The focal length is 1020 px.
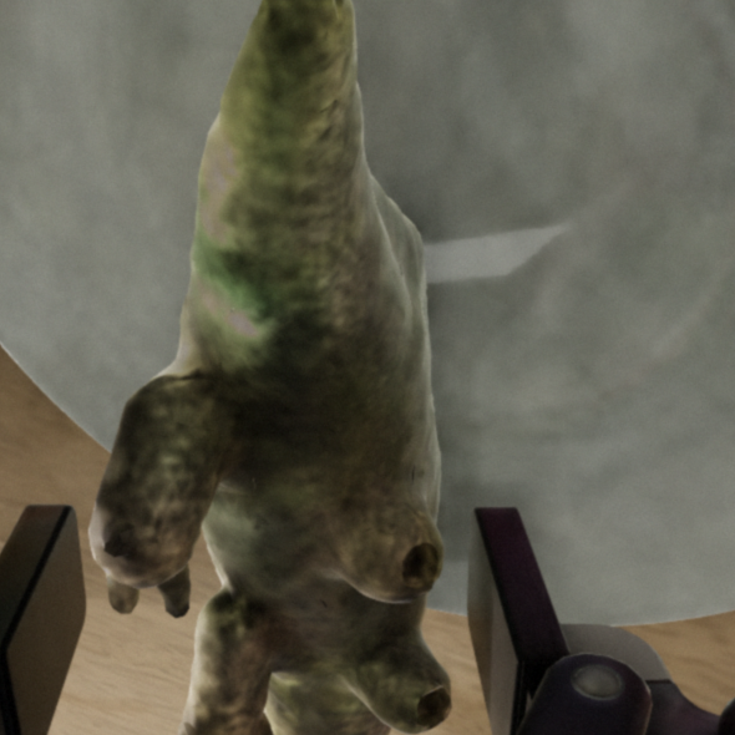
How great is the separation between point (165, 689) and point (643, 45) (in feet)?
0.81

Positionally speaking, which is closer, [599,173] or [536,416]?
[599,173]

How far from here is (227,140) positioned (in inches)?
3.64

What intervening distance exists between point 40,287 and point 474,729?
155 mm

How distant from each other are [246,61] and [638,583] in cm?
12.2

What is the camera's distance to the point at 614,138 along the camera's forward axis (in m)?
0.14

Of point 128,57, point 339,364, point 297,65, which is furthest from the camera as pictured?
point 128,57

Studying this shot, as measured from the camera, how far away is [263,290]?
104mm

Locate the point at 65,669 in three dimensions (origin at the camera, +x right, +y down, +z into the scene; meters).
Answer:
(-0.044, 0.044, 0.145)

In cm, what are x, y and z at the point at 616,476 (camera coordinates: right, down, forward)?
(4.1, 1.8, 16.9)

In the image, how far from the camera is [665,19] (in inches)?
4.85

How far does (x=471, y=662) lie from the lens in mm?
237

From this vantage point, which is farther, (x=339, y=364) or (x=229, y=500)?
(x=229, y=500)

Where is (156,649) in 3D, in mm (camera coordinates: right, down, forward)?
(-62, 82, 292)

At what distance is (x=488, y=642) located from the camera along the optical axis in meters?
0.14

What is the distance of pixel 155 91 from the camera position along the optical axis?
0.512ft

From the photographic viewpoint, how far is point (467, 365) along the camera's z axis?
17.0cm

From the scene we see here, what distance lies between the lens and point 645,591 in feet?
0.57

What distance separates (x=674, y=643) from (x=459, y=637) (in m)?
0.05

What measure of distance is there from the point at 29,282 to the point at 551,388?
9.4 centimetres

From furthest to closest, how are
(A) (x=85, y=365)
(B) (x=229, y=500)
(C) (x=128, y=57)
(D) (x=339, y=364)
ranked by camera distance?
1. (A) (x=85, y=365)
2. (C) (x=128, y=57)
3. (B) (x=229, y=500)
4. (D) (x=339, y=364)

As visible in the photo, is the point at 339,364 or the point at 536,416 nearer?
the point at 339,364

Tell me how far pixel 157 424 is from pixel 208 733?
61mm
